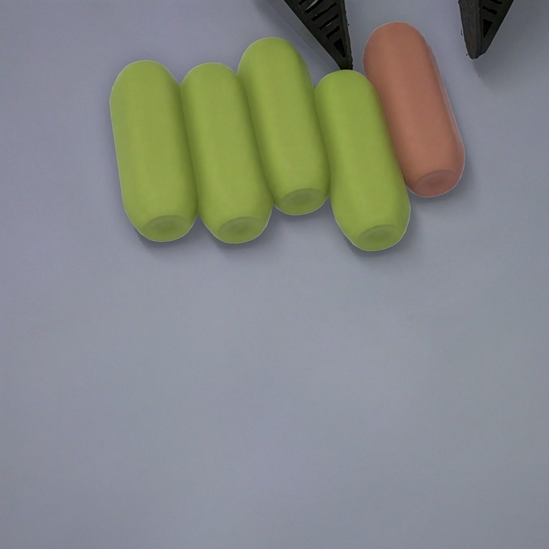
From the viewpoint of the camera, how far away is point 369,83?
0.484 metres

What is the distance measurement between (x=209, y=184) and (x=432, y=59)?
0.253ft

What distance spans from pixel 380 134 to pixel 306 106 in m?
0.022

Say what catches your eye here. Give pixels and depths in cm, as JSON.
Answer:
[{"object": "salmon pink cylinder", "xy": [396, 66], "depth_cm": 48.5}, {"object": "yellow green cylinder", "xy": [225, 168], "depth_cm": 46.5}]

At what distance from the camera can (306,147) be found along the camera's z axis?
1.540ft

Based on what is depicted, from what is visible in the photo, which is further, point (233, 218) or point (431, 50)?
point (431, 50)

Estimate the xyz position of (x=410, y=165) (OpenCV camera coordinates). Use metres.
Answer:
(0.037, -0.029, 0.473)

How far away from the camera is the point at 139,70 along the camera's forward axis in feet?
1.580

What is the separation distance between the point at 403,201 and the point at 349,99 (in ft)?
0.111

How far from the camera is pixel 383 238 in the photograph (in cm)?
46.9

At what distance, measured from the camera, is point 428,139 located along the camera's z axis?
472 mm

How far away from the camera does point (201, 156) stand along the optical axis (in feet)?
1.541

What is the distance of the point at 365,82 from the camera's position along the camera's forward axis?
0.483m

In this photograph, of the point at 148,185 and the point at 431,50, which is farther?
the point at 431,50

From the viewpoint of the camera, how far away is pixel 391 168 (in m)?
0.468

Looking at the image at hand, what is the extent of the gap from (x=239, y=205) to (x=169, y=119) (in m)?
0.033

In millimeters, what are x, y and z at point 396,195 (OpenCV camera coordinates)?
(32, -21, 464)
